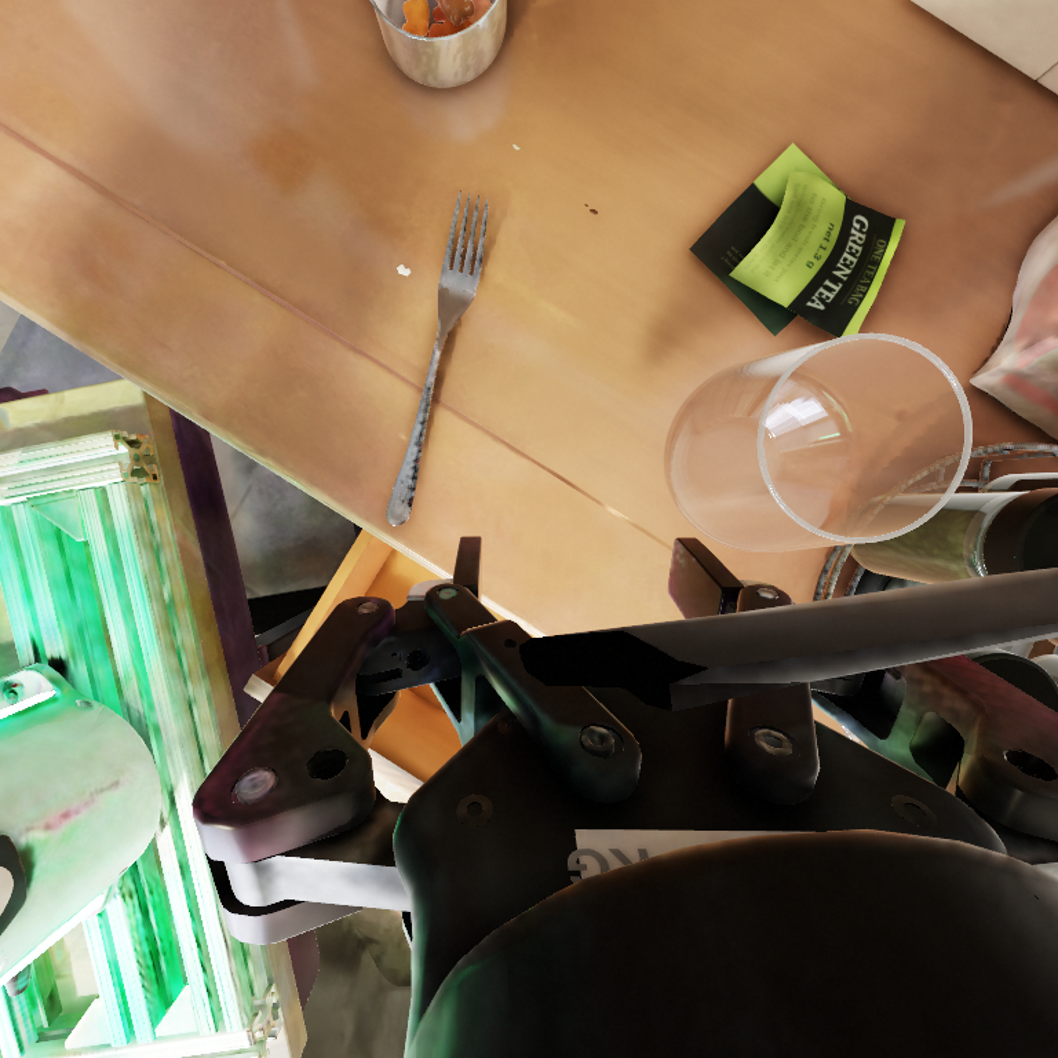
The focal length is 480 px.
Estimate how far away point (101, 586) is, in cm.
35.8
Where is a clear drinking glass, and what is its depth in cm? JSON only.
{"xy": [824, 415], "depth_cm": 24.3}
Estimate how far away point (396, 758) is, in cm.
41.9
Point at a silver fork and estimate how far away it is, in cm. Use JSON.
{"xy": [452, 296], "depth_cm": 27.1}
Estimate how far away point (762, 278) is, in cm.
25.7
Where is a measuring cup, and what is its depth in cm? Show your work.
Location: (420, 54)
Endpoints: (385, 44), (501, 44)
Span in the image = 501 − 385 = 116 px
True span ≈ 6.1 cm
Depth = focal length × true span / span in the image = 480 × 6.1 / 116 = 25.2 cm
